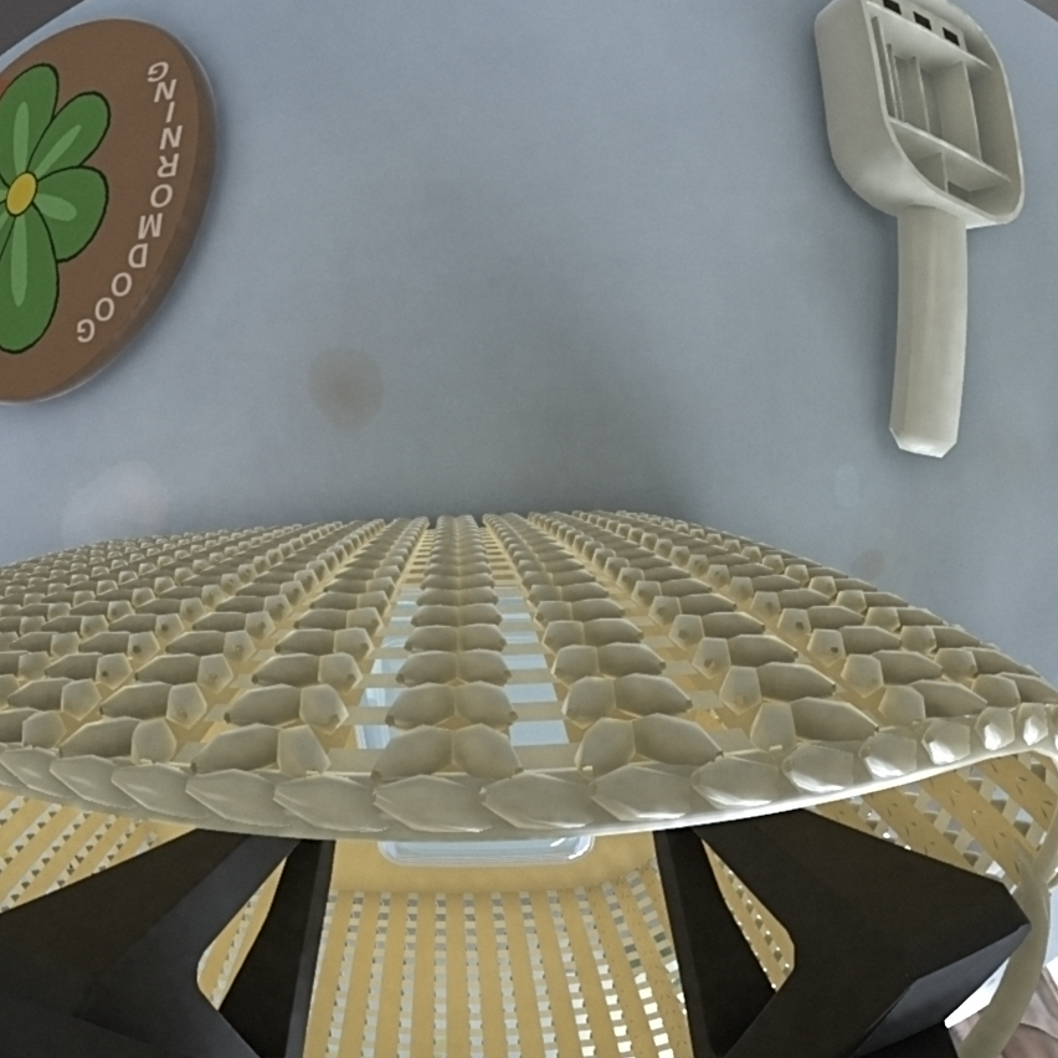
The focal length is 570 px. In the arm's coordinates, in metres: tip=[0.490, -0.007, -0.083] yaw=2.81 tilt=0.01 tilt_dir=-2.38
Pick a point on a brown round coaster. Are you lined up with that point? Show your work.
Brown round coaster: at (9, 256)
Spot straight below the gripper: (490, 761)
Error right in the image ≈ -0.106 m
Error up in the image ≈ 0.119 m
Image right, in the arm's axes = (cos(yaw), sin(yaw)) = (cos(2.81), sin(2.81)) = (-0.946, 0.326)
Image up, in the arm's axes = (-sin(yaw), cos(yaw)) = (-0.326, -0.946)
Move = error right · image right + error up · image up = -0.106 · (-0.946, 0.326) + 0.119 · (-0.326, -0.946) = (0.061, -0.147) m
Goal = tip + move = (0.490, -0.007) + (0.061, -0.147) = (0.551, -0.154) m
Length of the move = √(0.061² + (-0.147)²) = 0.159 m
Lined up (within 0.02 m)? 0.159 ≥ 0.02, so no
